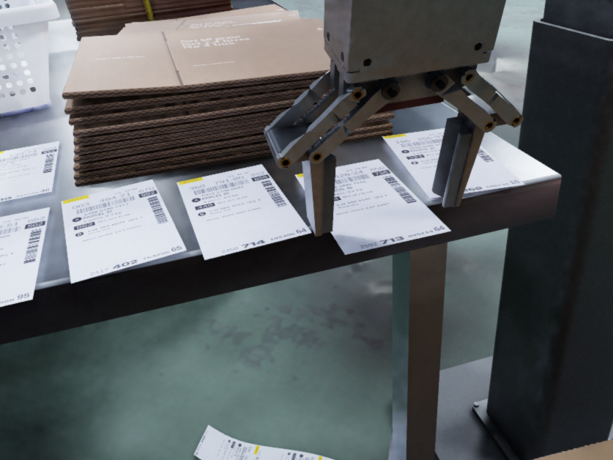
The white shipping label near (387, 214) or the flat brown mailer box near (299, 53): which one is farther away from the camera?
(A) the white shipping label (B) the flat brown mailer box
=> B
The white plastic basket near (33, 40) is how far from the camera?
(A) 0.65 m (B) 2.99 m (C) 1.40 m (D) 6.42 m
=> A
Tell me the distance between the camera and the point at (202, 12).
(A) 0.71 m (B) 0.46 m (C) 1.10 m (D) 1.69 m
=> C
Check the photo: how much farther is the point at (387, 338) than the point at (422, 402)?
(A) 0.74 m (B) 0.47 m
=> A
Can you tell how far the point at (568, 387) is from the camera?
(A) 0.87 m (B) 0.54 m (C) 0.33 m
=> A
depth from camera for the point at (209, 349)
(A) 0.95 m (B) 0.64 m (C) 0.43 m (D) 1.41 m
=> D
